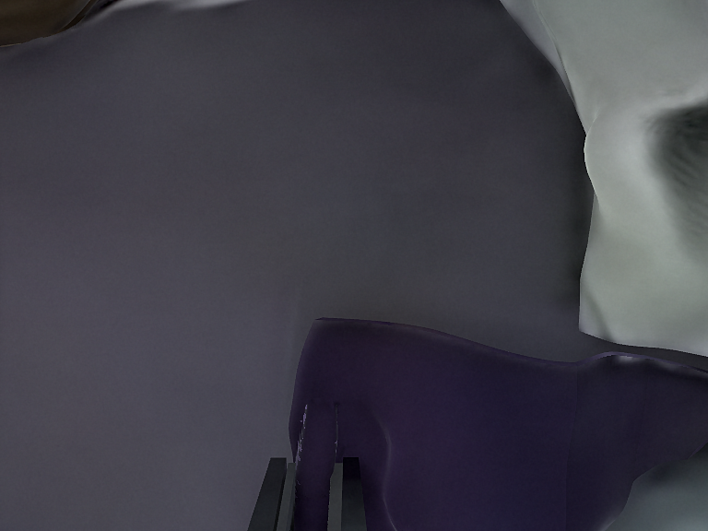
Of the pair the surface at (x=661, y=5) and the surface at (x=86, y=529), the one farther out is the surface at (x=86, y=529).
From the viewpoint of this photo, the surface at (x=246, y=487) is 19.3 centimetres away.
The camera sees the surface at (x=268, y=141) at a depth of 17.5 centimetres.
